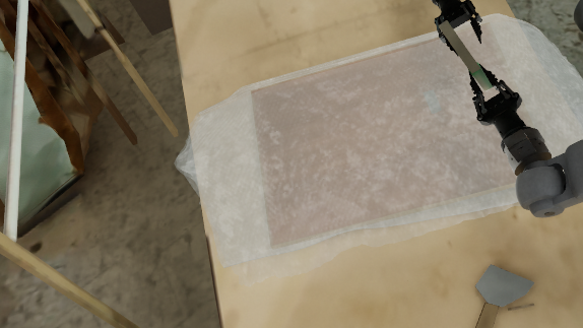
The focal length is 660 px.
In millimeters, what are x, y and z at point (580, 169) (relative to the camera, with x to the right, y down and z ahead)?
(488, 9, 1087)

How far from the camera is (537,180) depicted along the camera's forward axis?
1.145 meters

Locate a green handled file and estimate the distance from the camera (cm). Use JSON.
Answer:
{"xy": [473, 67], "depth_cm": 131.7}

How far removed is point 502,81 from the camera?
128.6 centimetres

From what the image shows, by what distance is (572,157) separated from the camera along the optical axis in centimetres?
110.6

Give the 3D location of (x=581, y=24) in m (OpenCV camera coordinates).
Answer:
(0.733, -0.352, 1.627)

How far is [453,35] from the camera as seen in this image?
1.210m

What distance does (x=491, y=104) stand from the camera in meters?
1.284

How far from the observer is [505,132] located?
123.9cm

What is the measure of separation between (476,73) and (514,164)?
233mm

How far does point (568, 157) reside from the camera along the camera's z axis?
1116mm

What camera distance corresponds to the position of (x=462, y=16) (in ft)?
4.737

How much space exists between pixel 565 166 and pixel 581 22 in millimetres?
656
